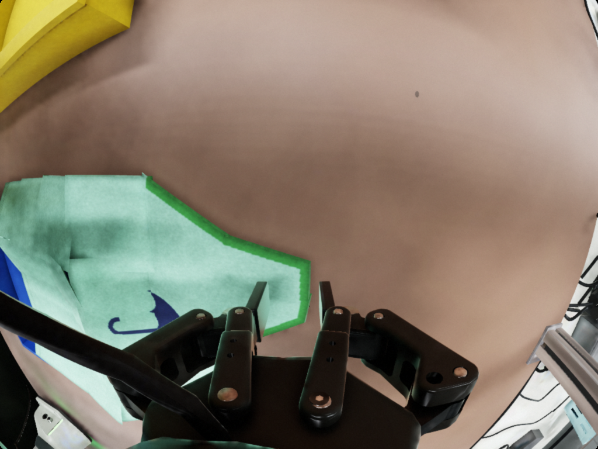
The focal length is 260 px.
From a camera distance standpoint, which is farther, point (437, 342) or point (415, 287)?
point (415, 287)

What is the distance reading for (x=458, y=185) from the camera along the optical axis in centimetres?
17.0

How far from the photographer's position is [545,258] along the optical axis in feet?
0.596

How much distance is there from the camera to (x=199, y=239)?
18.6cm

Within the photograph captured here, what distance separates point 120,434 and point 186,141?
2.107 ft

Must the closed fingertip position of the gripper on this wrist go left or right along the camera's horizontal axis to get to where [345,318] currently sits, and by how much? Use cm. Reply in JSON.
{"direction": "right", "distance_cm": 2.3}

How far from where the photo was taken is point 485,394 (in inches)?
9.38

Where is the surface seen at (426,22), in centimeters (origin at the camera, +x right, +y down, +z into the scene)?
(9.8, -15.5, 13.7)

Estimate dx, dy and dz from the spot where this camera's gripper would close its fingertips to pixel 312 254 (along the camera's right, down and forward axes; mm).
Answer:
(13, -23, 30)

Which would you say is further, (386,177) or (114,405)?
(114,405)

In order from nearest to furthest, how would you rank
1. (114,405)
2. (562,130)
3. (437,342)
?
(437,342) < (562,130) < (114,405)

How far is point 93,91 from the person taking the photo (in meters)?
0.160

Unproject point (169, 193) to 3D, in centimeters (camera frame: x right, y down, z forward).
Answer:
(-10.0, -2.4, 17.9)

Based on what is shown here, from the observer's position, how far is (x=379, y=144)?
0.546ft

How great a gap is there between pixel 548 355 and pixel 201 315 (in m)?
0.398

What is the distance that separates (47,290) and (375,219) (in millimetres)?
405

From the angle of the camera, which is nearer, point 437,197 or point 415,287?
point 437,197

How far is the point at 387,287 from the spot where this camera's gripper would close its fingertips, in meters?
0.083

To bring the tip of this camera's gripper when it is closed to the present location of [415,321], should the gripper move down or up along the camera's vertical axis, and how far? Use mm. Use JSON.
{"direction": "down", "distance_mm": 42}

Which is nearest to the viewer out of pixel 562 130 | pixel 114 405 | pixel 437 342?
pixel 437 342

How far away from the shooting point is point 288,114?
0.164m

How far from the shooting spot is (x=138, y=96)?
16.2cm

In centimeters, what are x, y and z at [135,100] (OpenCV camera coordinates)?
(-13.4, -10.2, 16.3)

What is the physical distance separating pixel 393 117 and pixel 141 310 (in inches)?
10.57

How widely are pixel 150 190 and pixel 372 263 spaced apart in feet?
0.600

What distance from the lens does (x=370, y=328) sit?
102 mm

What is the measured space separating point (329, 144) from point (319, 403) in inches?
5.99
